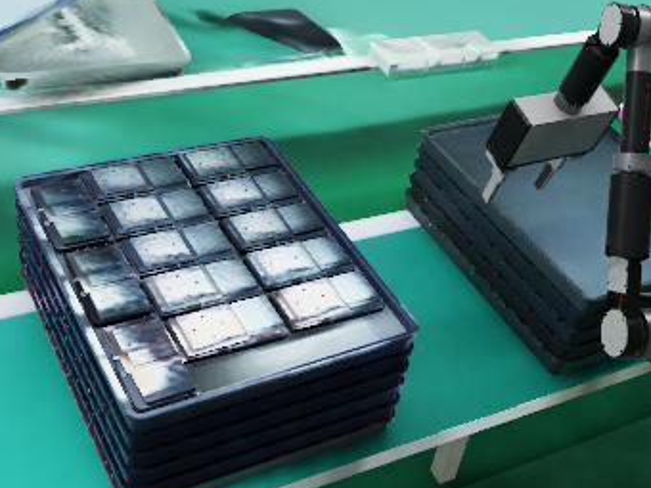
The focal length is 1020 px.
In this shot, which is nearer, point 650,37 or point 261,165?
point 650,37

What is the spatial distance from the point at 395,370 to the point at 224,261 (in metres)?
0.23

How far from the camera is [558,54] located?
2.14 m

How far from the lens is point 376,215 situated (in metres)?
1.61

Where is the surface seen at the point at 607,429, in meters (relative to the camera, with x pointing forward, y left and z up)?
(2.368, -0.663, -0.437)

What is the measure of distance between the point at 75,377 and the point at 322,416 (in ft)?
0.93

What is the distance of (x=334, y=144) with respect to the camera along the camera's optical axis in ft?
5.73

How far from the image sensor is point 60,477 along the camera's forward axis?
1.16 m

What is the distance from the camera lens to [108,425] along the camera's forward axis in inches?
43.66

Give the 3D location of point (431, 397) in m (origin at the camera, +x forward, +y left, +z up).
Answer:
(1.319, -0.138, -0.198)

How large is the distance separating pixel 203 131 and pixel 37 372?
1.926 feet

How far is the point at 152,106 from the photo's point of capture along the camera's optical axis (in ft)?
5.76

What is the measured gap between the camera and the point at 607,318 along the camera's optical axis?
3.856 ft

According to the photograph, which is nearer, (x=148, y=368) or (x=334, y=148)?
(x=148, y=368)

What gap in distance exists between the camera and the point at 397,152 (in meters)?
1.76

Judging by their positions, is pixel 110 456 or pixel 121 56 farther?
pixel 121 56

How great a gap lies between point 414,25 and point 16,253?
40.49 inches
